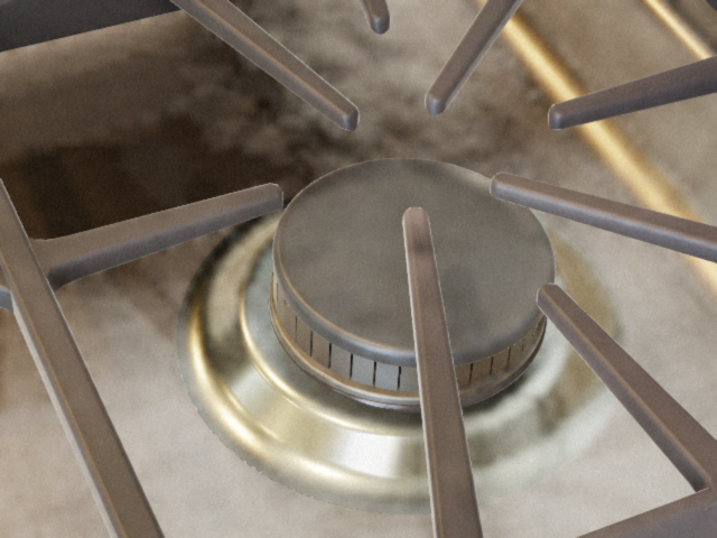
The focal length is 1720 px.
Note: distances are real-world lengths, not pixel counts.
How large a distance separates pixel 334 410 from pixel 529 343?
0.062m

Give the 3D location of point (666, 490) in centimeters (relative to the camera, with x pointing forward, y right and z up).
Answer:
(49.7, 8.9, -6.4)

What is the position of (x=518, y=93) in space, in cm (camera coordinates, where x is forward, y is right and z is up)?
(62.2, 5.8, 6.3)

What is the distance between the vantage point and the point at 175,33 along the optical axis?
0.640 meters

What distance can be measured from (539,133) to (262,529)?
7.68 inches

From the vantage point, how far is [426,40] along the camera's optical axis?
0.641 meters

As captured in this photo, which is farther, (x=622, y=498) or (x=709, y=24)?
(x=709, y=24)

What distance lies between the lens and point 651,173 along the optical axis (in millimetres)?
583

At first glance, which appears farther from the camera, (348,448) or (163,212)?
(348,448)

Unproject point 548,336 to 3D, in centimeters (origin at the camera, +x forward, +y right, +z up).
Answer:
(52.0, 5.7, -2.1)

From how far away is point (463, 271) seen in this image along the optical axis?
501 mm

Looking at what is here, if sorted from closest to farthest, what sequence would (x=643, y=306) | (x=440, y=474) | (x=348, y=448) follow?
(x=440, y=474) < (x=348, y=448) < (x=643, y=306)

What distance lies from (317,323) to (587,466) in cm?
9.1

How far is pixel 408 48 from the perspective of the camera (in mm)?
638

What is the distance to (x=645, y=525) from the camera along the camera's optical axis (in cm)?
39.3

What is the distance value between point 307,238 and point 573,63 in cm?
15.7

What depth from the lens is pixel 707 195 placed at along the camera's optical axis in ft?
1.849

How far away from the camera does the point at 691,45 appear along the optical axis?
0.574 metres

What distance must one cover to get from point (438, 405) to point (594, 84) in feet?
0.738

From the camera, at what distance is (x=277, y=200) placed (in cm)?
47.2

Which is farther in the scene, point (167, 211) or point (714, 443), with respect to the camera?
point (167, 211)

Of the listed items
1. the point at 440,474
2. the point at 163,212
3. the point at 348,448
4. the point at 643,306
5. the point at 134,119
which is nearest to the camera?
the point at 440,474

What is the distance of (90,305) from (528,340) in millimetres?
139
